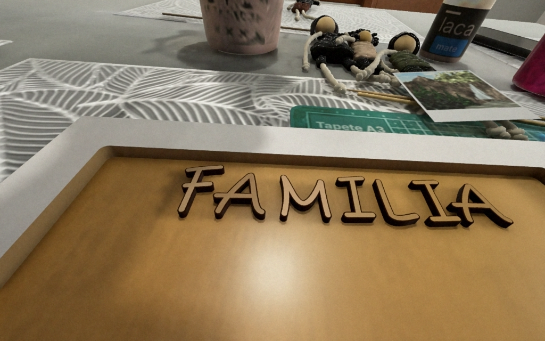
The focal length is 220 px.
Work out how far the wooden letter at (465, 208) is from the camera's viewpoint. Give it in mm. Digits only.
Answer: 82
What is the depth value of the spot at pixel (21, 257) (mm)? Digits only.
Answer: 61
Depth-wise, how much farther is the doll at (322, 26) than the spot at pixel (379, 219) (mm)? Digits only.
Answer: 179
